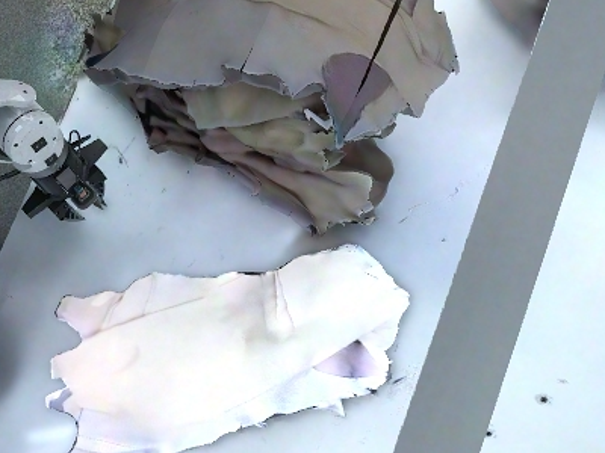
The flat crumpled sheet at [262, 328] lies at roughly 2.41 meters from the camera.
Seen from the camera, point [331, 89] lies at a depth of 2.17 meters.
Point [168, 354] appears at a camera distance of 2.40 meters.
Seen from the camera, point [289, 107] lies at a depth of 2.23 meters.
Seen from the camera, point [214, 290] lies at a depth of 2.43 meters.
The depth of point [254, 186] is 2.47 meters.
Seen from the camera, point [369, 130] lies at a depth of 2.19 meters.
